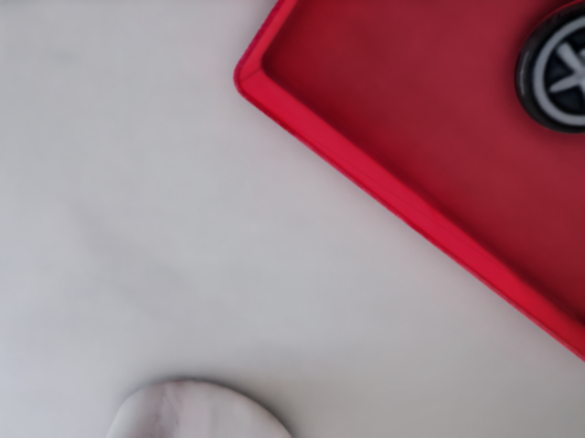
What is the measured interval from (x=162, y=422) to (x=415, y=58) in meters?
0.216

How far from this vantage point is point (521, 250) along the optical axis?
21.7 centimetres

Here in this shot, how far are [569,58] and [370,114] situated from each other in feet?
0.233

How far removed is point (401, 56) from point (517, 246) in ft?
0.309

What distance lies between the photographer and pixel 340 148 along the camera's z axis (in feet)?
0.651

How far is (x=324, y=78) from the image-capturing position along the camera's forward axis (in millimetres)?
203

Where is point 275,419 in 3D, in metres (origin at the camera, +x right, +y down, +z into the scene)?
(-0.009, 0.112, 0.288)

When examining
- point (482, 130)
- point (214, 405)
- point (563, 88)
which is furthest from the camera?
point (214, 405)

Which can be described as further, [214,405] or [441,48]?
[214,405]

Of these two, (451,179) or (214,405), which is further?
(214,405)

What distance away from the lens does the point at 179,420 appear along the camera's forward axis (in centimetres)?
26.7

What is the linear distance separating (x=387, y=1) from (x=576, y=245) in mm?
125

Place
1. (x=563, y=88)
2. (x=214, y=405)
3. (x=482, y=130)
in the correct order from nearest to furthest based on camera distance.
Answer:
(x=563, y=88)
(x=482, y=130)
(x=214, y=405)

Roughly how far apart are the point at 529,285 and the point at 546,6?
112mm

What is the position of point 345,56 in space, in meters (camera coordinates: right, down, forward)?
(0.020, -0.063, 0.197)

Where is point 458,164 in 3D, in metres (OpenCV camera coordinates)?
(0.067, -0.022, 0.207)

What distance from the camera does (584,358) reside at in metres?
0.198

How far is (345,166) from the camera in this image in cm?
18.8

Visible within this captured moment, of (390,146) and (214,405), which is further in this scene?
(214,405)

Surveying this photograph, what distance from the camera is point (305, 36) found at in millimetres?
197

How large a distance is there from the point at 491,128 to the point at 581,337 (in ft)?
0.315

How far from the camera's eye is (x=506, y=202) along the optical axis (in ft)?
0.687

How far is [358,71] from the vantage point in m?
0.199
